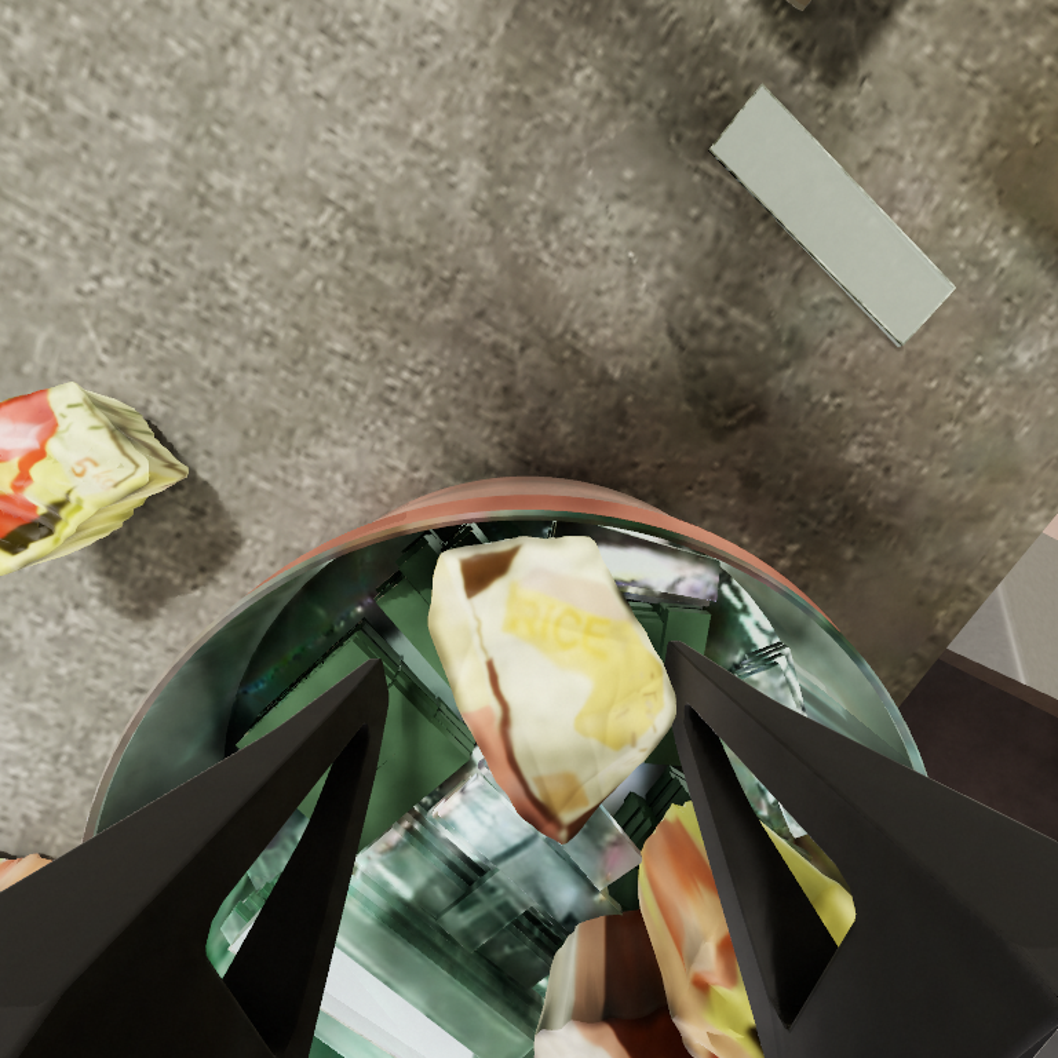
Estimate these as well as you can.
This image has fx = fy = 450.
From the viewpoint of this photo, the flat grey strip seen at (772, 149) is 5.9 in away.
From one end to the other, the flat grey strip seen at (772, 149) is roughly 3.8 in.
